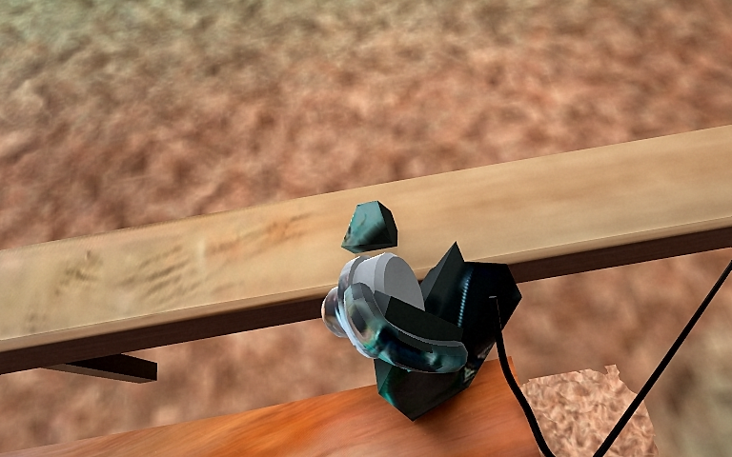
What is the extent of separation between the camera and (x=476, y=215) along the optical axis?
791mm

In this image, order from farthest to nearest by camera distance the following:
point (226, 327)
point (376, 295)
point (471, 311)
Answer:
point (226, 327)
point (471, 311)
point (376, 295)

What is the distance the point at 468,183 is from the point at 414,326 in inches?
12.75

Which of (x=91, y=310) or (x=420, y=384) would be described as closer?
(x=420, y=384)

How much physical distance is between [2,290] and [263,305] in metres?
0.426

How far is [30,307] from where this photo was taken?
0.772 m

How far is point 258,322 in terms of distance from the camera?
0.856 m

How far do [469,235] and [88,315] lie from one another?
0.612 meters

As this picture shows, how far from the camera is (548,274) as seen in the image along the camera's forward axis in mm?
870

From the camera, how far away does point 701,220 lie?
764 millimetres

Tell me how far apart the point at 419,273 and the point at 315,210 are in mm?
202

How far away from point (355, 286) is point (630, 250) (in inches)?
19.79

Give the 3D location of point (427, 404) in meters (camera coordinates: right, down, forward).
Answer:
(0.088, 0.251, 0.694)

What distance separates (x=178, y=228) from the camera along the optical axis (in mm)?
815

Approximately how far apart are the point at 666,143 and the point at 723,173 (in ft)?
0.320

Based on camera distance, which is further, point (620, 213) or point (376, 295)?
point (620, 213)

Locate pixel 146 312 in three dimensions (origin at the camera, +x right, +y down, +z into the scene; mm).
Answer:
(-341, 131, 754)

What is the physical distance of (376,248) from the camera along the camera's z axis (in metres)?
0.771

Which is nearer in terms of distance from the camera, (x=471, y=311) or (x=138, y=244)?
(x=471, y=311)

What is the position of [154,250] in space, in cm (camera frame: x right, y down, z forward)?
(-34.7, 3.7, 80.0)

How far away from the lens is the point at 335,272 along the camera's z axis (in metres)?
0.770

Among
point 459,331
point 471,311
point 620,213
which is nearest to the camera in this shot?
point 459,331

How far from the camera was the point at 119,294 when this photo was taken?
0.771 metres
